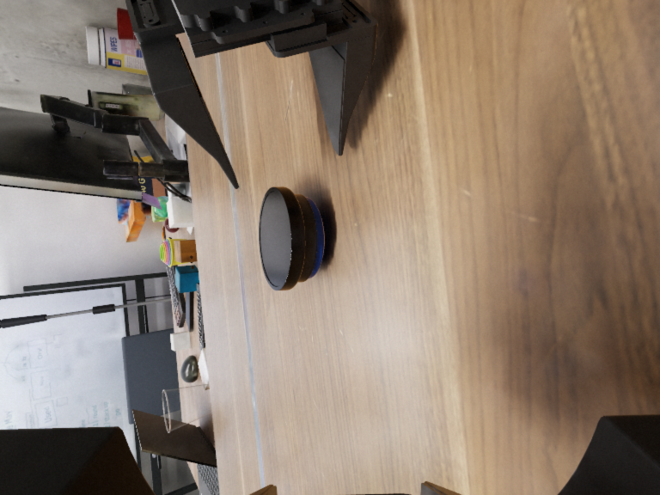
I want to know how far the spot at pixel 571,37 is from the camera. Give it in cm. 14.6 cm
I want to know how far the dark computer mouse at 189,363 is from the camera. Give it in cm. 105.3 cm
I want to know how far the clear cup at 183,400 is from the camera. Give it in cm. 78.2 cm
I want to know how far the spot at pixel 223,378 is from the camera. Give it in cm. 63.7 cm
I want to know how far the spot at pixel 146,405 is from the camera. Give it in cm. 177.6 cm
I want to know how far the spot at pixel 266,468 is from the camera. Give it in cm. 48.2 cm
